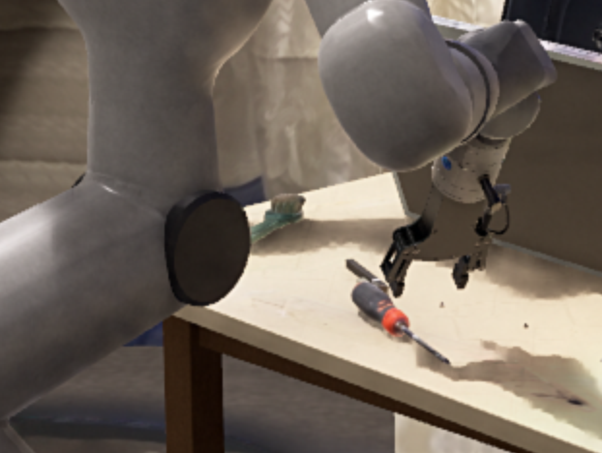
The range from the camera to the spot at pixel x=457, y=407 is two hundred sixty-five centimetres.
Between the spot at pixel x=4, y=16 and the spot at pixel x=4, y=264, the one that comes first in depth is the spot at pixel x=4, y=264.
Relative to the camera, the spot at pixel x=459, y=57 sits at a depth of two hundred twenty-nine centimetres.
The segment joining the spot at pixel x=4, y=16 and the spot at pixel x=132, y=293 has a length of one hundred twenty-five centimetres.
